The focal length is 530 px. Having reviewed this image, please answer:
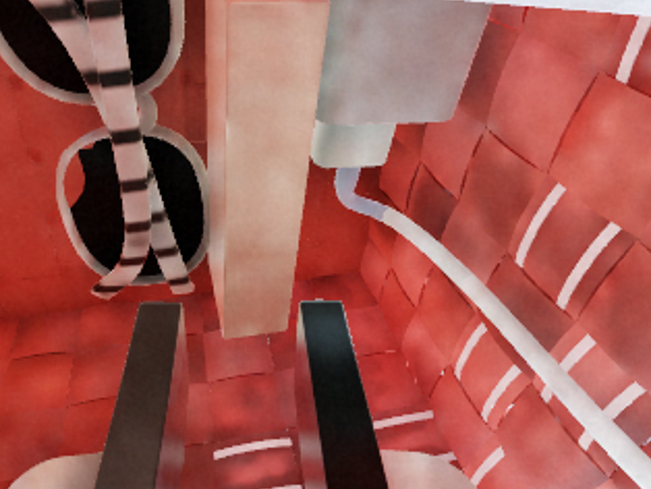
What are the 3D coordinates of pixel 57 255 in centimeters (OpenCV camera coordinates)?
(-6.5, 0.2, 11.9)

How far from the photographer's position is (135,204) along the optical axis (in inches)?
3.76

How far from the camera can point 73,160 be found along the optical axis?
0.337 feet

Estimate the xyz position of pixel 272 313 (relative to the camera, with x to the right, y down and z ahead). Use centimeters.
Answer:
(-1.3, 1.4, 11.7)

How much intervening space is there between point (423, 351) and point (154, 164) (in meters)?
0.074

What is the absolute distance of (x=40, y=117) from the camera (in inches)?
3.69

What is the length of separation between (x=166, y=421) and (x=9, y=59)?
0.066 m

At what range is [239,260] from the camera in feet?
0.335

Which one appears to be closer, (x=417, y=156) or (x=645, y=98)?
(x=645, y=98)

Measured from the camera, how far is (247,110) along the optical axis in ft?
0.261

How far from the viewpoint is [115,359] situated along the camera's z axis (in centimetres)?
12.6

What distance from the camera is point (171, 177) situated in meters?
0.111

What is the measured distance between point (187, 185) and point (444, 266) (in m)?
0.056

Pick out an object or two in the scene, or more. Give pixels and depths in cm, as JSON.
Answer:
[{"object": "wooden block", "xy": [264, 127], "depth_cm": 8.3}, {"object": "striped sunglasses", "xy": [59, 19], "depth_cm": 6.9}]

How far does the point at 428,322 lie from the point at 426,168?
3.4 cm

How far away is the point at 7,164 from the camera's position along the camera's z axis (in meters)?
0.099

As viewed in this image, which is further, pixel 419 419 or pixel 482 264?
pixel 419 419

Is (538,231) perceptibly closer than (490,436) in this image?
Yes
